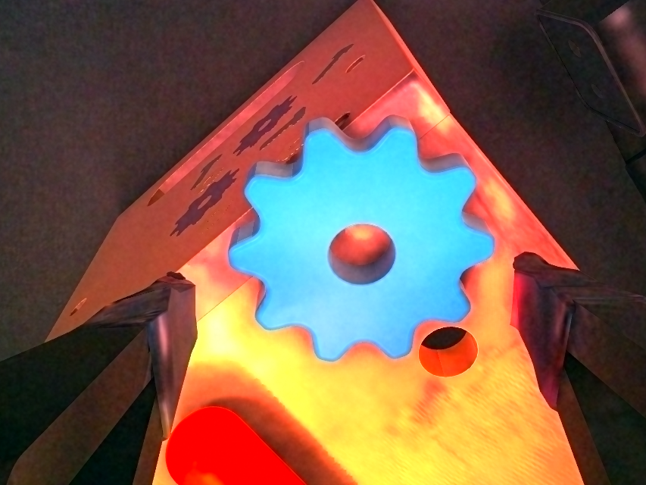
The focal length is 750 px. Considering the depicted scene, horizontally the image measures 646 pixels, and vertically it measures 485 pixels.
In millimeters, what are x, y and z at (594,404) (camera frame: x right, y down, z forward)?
(46, 27, 124)

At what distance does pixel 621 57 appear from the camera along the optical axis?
22.0cm

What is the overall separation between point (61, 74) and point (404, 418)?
178 millimetres

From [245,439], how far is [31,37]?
0.17 meters

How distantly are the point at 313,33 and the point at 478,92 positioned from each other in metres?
0.06

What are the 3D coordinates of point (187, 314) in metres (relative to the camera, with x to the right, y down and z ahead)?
(-0.026, 0.014, 0.144)

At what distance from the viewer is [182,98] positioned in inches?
10.83

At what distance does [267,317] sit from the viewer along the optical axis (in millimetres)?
156

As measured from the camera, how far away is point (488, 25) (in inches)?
10.46

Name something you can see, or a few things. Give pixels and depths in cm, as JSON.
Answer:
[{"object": "light blue gear", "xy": [310, 299], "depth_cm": 15.5}]

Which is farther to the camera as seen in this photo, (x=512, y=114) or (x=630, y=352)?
(x=512, y=114)

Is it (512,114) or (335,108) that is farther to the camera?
(512,114)

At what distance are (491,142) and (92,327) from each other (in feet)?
0.65

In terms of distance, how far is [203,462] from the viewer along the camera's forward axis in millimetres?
160

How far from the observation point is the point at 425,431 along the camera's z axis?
182mm

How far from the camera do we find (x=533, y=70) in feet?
0.90

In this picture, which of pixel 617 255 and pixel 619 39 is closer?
pixel 619 39

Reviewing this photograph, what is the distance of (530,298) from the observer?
14.1 centimetres
